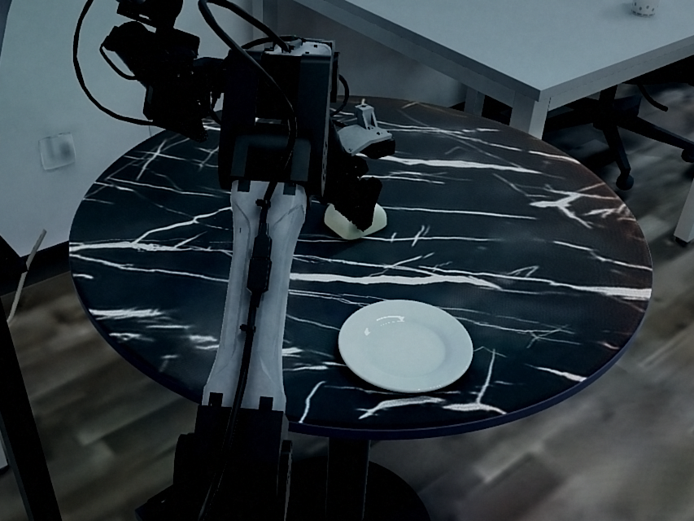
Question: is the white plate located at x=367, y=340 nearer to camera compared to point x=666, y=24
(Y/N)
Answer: Y

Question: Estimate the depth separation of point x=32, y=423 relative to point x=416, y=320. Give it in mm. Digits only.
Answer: 293

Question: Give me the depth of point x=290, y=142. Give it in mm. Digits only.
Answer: 643

